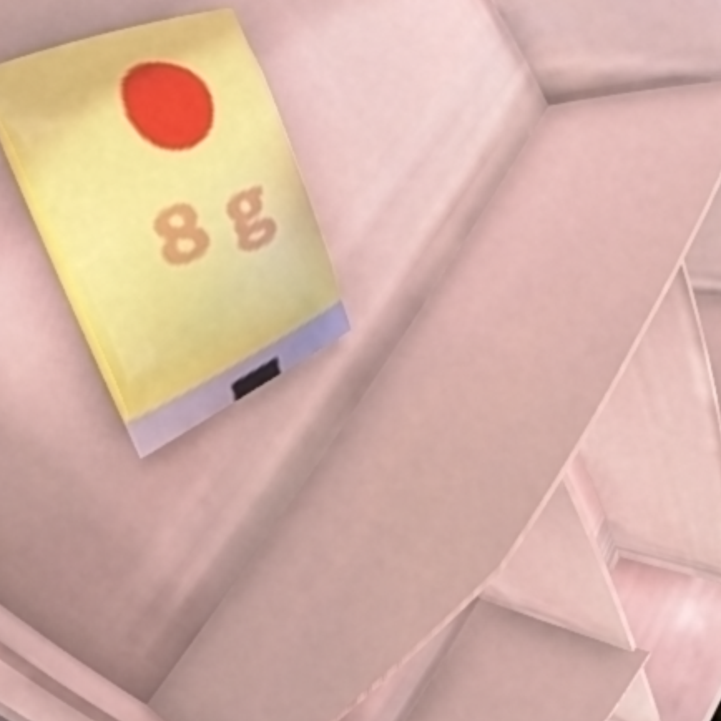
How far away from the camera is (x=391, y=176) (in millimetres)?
116

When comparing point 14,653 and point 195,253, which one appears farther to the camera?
point 195,253

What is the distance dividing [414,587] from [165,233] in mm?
51

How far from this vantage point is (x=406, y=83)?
0.391 ft

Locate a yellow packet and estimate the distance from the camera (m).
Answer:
(158,143), 0.074 m

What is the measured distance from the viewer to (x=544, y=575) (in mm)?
113

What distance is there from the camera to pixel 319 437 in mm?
106

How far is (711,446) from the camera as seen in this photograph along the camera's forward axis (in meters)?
0.137

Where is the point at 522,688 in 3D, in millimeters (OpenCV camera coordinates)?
(34, 61, 121)

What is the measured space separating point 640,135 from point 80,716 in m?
0.134

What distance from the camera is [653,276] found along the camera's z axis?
0.097 meters

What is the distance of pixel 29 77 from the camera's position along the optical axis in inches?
2.63

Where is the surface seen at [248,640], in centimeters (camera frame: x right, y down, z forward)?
(-1.4, 3.7, 8.6)

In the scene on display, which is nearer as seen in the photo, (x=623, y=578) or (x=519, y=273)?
(x=519, y=273)

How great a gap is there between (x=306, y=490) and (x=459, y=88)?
0.084 m

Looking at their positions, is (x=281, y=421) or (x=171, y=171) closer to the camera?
(x=171, y=171)

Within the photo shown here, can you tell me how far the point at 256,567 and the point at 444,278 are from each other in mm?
62

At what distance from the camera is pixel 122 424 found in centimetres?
8.3
